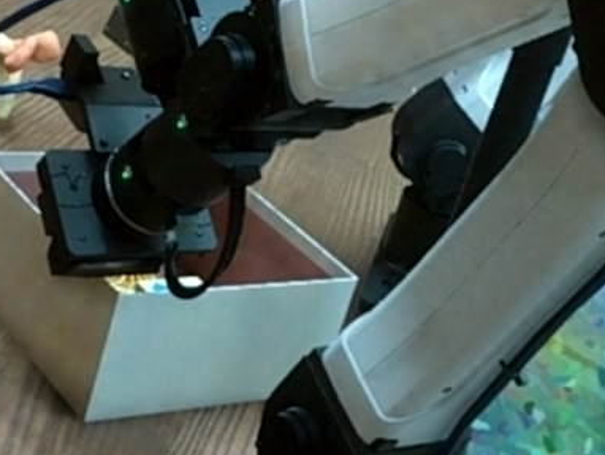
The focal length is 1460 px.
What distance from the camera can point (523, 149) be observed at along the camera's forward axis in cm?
57.8

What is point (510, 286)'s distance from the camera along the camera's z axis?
23.05 inches

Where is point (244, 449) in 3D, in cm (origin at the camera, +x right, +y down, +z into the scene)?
(-3.6, 14.0, 91.5)

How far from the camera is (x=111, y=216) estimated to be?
813mm

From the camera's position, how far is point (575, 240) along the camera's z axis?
1.838ft

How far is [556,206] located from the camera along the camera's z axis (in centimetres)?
56.4

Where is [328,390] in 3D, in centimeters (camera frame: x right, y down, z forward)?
(1.2, 7.4, 66.0)

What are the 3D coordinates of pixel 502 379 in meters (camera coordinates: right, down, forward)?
(0.085, 0.065, 0.620)

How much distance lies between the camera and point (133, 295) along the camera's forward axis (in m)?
0.860

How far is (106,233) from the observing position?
81.9 centimetres

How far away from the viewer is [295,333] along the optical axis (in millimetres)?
962

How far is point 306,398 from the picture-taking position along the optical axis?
670 millimetres
